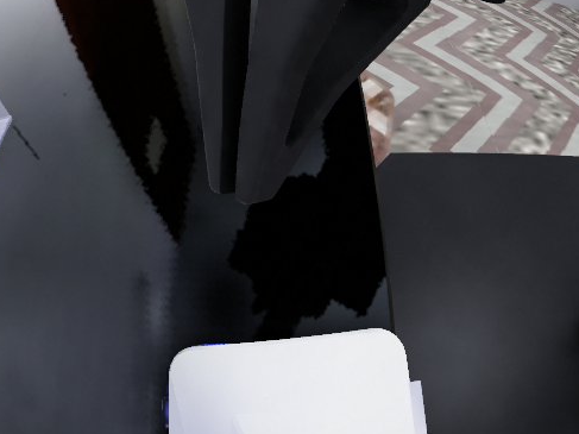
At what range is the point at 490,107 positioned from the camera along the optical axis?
0.85 meters

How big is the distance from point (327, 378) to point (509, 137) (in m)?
0.90

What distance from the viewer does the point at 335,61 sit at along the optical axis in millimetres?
92

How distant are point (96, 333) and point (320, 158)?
0.11m

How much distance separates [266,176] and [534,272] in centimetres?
40.9

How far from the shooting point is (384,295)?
4.92 inches

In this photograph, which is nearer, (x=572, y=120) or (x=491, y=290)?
(x=491, y=290)

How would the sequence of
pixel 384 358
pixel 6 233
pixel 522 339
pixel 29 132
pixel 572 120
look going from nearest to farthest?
pixel 384 358 → pixel 6 233 → pixel 29 132 → pixel 522 339 → pixel 572 120

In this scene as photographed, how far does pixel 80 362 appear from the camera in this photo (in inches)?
4.43

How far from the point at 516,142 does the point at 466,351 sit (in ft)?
2.16

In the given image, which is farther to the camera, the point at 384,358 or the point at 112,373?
the point at 112,373

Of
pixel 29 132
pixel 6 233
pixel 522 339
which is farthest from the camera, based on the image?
pixel 522 339

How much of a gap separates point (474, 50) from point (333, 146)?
107.5cm

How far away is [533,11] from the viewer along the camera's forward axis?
1165 mm

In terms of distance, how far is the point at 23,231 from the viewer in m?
0.14

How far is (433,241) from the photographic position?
0.40m

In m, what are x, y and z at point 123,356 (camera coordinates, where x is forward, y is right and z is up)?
(0.114, -0.055, -0.045)

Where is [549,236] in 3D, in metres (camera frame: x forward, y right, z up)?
(0.399, 0.315, -0.020)

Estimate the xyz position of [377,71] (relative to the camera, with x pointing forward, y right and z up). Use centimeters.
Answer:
(90.6, 21.7, 36.1)

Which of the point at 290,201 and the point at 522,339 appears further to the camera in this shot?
the point at 522,339

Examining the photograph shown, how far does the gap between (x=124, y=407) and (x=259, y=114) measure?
98 mm

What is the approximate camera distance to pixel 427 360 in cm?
33.3

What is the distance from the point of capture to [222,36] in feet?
0.22
